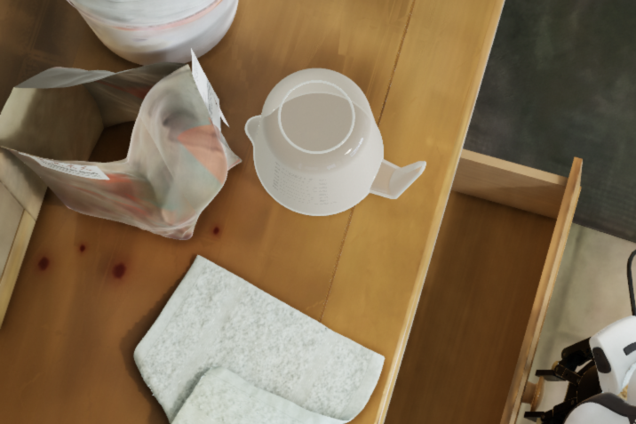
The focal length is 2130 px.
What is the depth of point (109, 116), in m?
2.123
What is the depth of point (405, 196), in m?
2.143
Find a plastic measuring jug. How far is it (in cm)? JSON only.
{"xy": [314, 156], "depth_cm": 202.0}
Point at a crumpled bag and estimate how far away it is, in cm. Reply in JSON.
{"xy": [162, 189], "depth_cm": 197.7}
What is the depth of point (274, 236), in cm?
212.9
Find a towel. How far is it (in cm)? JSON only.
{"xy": [265, 359], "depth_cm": 209.9}
